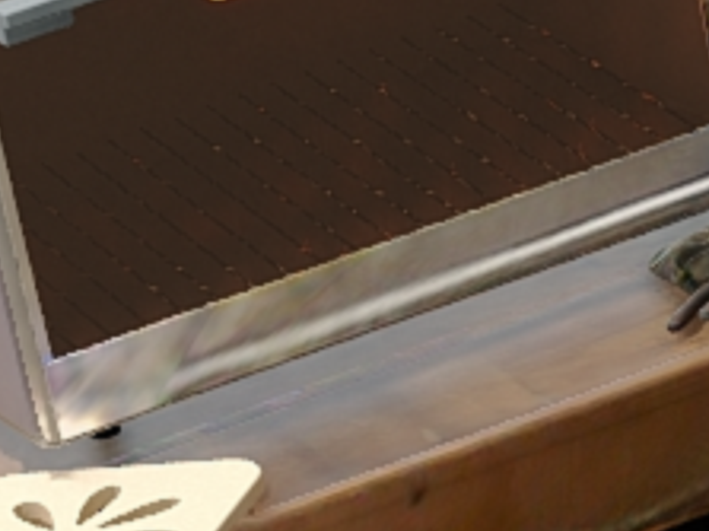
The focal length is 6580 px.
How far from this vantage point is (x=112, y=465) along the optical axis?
3751 mm

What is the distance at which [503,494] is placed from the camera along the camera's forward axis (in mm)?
3671

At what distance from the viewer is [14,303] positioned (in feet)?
12.093

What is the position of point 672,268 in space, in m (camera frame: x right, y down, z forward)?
(0.185, 0.002, 3.833)

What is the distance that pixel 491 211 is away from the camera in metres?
3.793

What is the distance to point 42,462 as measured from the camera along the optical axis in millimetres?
3777

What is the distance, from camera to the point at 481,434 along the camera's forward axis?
144.83 inches

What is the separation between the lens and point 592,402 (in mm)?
3691

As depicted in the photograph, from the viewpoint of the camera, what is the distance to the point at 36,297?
12.097ft

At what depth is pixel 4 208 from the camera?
366.8 centimetres
